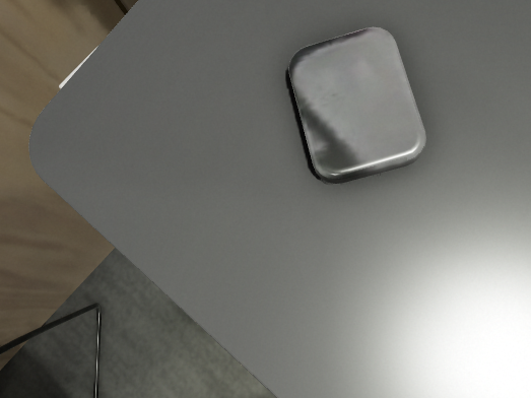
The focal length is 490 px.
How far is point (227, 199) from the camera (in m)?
0.144
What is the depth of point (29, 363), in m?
1.104
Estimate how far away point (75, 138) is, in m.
0.156
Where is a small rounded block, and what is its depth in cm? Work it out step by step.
Position in the image: (340, 107)
Opposite edges: (338, 36), (376, 174)
Apparent size = sqrt((376 - 338)^2 + (174 - 36)^2) = 143 px
Physical size: about 4.2 cm
Distance = focal length * physical size / apparent size = 490 * 4.2 / 143 = 14.4 cm
